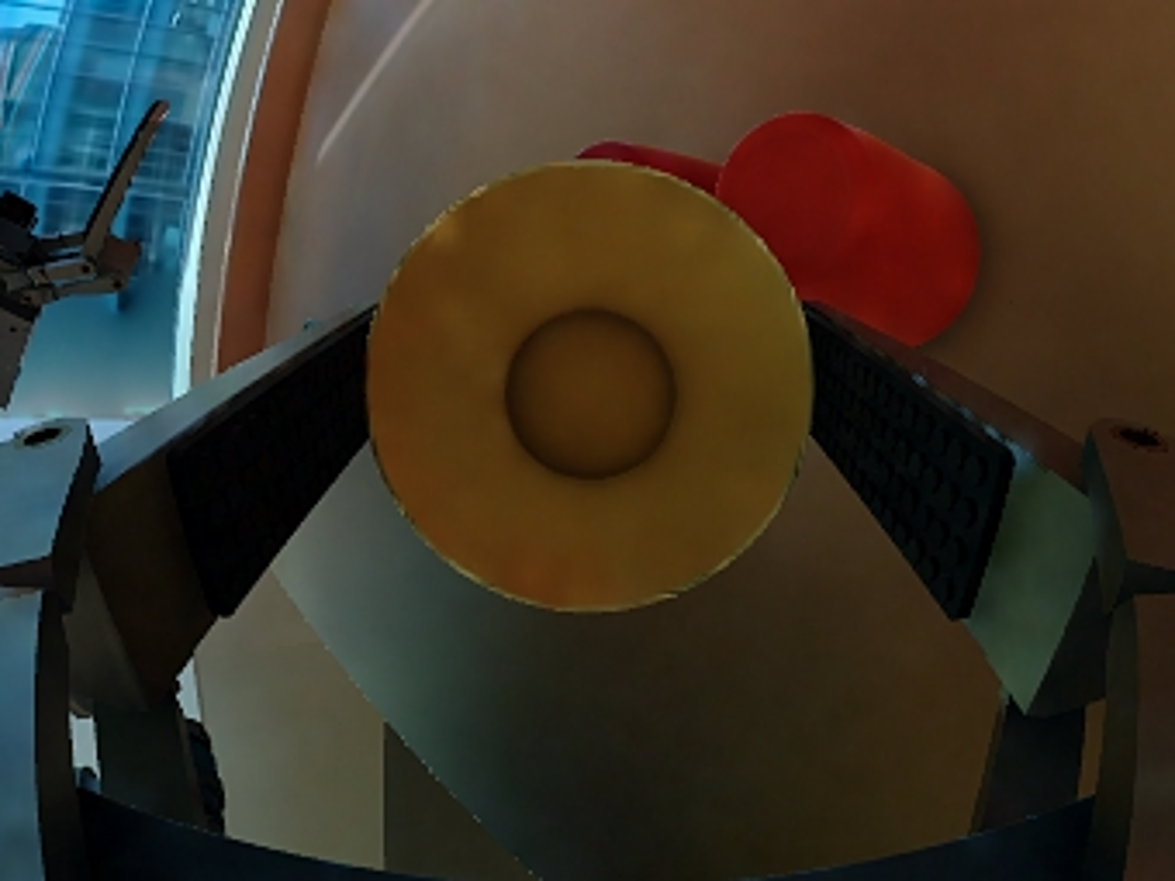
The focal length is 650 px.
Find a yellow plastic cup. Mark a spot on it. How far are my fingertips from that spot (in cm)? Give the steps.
Where the fingertips would meet: pixel (591, 341), depth ≈ 13.4 cm
Yellow plastic cup: pixel (509, 343), depth ≈ 18.0 cm
Ahead = object depth − fingertip depth = 18.0 − 13.4 = 4.6 cm
Right of the fingertips ≈ -2.3 cm
Down from the fingertips ≈ -0.2 cm
Total distance = √(ahead² + right² + down²) = √(4.6² + (-2.3)² + (-0.2)²) = 5.1 cm
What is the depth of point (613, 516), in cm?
15.2
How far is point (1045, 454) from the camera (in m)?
0.050
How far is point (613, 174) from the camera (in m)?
0.109
